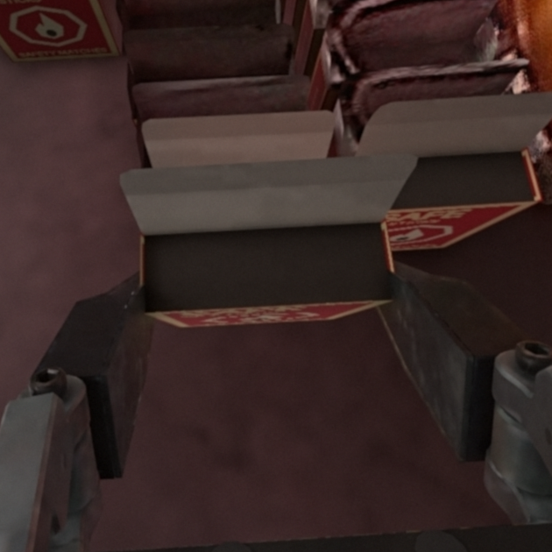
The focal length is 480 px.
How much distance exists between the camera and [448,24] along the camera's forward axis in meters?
0.175

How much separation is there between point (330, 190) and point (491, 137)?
0.086m

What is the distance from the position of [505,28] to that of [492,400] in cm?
22.8

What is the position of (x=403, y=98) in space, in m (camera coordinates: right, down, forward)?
(0.045, -0.065, 0.171)

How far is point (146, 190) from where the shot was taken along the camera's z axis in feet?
0.303

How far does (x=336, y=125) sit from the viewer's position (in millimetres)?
170

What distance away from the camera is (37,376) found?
0.232 feet

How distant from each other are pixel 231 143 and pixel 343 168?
6.3cm

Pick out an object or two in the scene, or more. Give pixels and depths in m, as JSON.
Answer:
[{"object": "open red box", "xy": [286, 265], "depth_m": 0.116}]

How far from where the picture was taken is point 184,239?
0.377 feet

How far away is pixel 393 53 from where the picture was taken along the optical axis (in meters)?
0.182

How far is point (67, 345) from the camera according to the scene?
8.5 centimetres

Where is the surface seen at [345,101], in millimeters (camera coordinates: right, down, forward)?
(24, -64, 168)

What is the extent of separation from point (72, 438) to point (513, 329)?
0.073 meters

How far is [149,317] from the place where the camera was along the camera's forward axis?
0.117 meters
